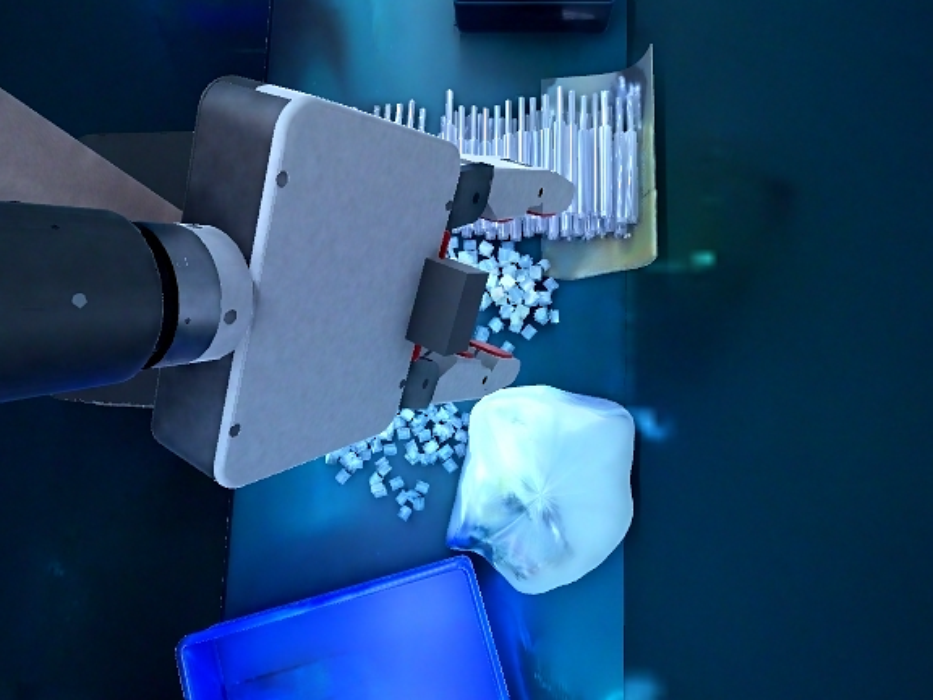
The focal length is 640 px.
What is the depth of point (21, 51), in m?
1.496
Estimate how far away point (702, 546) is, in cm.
62.9
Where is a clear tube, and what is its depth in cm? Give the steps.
Position in the image: (621, 159)
Edges: (620, 97), (620, 225)
Size in the image = 225 - 97 = 128 px
Physical size ~ 13.5 cm
Depth = focal length * physical size / size in the image = 640 * 13.5 / 128 = 67.5 cm
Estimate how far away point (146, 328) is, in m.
0.177
